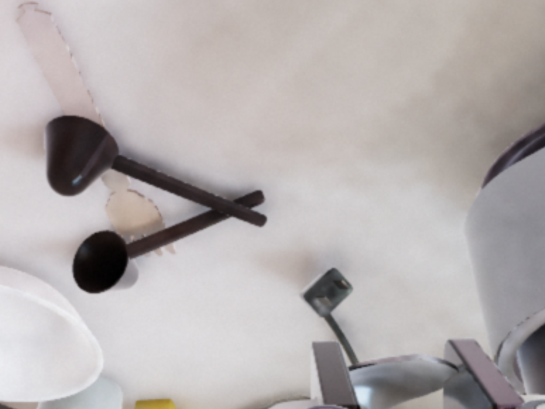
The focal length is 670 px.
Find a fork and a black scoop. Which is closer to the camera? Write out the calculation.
Fork: at (47, 34), depth ~ 27.0 cm
Black scoop: at (67, 144), depth ~ 29.7 cm
Depths: 27.0 < 29.7
Closer: fork
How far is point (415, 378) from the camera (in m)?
0.172
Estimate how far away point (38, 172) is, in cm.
33.3
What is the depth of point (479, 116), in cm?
29.9
